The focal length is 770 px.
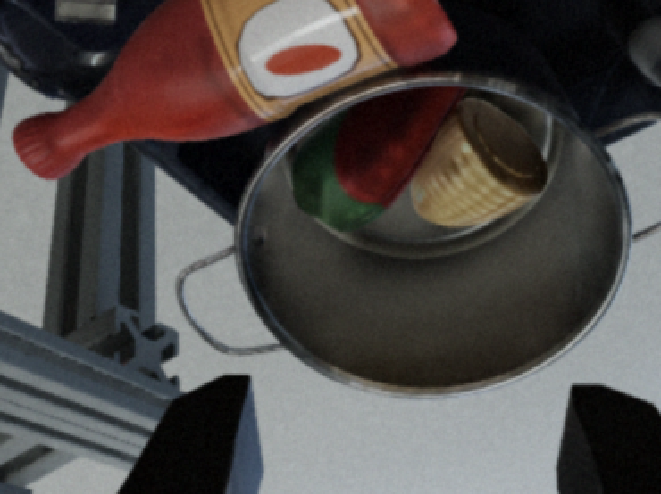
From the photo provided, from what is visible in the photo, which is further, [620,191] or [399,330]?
[399,330]

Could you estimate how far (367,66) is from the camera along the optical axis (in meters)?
0.160

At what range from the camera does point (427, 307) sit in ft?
0.791

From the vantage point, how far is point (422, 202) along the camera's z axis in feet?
0.745

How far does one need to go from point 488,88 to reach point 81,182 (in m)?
0.331

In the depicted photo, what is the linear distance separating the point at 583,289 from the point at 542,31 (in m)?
0.086

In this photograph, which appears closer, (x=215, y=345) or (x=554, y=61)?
(x=215, y=345)

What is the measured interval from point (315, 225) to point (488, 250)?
0.058m

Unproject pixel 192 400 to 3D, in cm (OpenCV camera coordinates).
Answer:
(-2.1, 2.3, 12.3)

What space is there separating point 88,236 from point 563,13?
0.865 ft

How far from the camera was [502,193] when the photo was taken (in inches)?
8.22

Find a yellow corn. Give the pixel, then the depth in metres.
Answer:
(504,159), 0.210 metres

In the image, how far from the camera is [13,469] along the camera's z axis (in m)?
0.401

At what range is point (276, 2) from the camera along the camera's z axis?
151 millimetres

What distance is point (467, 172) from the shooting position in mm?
207

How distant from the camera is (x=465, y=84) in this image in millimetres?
161

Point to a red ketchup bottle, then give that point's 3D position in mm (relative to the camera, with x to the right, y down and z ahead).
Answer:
[231,16], at (-20, -47, 155)

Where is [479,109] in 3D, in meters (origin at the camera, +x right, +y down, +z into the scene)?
(0.044, -0.040, 0.220)

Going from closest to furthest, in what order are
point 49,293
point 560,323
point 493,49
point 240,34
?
point 240,34 → point 493,49 → point 560,323 → point 49,293
